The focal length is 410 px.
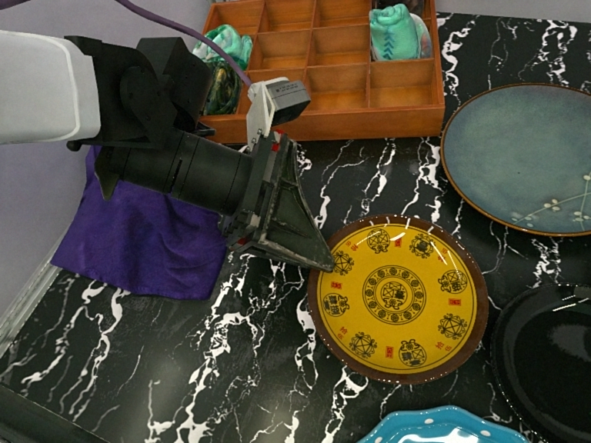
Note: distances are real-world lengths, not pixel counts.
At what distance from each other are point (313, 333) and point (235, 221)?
157 mm

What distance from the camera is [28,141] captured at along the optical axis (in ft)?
0.721

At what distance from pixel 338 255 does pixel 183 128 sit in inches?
7.19

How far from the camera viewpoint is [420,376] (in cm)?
32.3

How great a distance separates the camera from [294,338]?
16.80 inches

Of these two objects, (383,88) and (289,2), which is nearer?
(383,88)

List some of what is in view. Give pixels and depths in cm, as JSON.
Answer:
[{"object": "yellow patterned plate", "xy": [427, 316], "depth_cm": 35.8}]

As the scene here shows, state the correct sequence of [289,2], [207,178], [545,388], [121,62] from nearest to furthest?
1. [121,62]
2. [207,178]
3. [545,388]
4. [289,2]

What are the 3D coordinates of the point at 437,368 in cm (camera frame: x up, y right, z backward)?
(-11.6, 11.2, -32.7)

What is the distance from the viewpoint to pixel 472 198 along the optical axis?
44.5cm

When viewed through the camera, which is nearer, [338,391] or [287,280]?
[338,391]

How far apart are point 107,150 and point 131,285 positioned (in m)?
0.204

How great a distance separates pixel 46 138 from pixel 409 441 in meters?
0.354

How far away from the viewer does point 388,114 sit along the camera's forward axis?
0.501 m

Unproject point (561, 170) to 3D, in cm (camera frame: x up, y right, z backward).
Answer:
(5.8, 29.9, -46.4)

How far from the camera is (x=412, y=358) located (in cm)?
34.0

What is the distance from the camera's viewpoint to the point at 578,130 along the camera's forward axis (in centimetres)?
48.3

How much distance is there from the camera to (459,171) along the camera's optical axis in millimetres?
472
